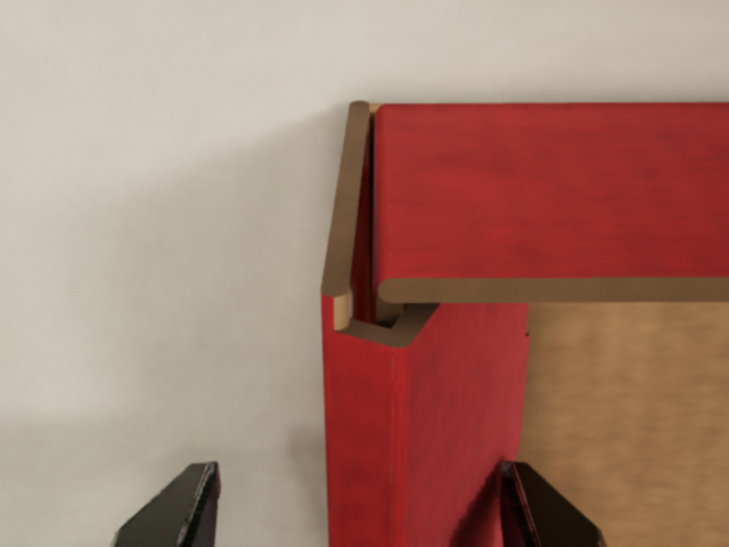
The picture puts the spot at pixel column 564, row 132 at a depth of 12.0 centimetres.
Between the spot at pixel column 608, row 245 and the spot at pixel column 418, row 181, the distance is 2.2 centimetres.
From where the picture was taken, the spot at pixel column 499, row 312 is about 11.9 centimetres away.
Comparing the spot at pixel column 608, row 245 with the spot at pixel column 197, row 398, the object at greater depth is the spot at pixel column 197, row 398.
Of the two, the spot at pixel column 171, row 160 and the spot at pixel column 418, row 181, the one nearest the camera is the spot at pixel column 418, row 181.
